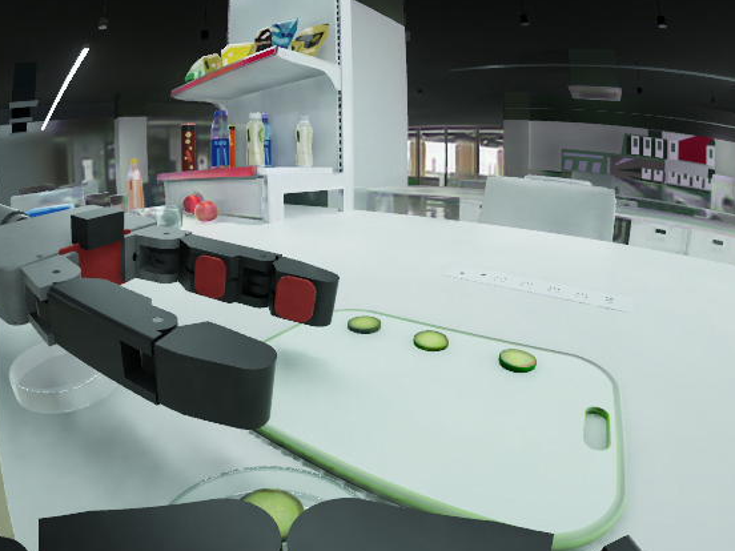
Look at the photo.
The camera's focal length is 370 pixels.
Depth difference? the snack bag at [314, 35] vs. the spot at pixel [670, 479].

92.0 cm

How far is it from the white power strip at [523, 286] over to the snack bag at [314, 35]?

108.2 cm

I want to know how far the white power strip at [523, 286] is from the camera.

50.0 cm

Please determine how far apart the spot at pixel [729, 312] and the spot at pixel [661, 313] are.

16.1 cm

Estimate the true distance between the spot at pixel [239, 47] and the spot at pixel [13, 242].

121.8 cm

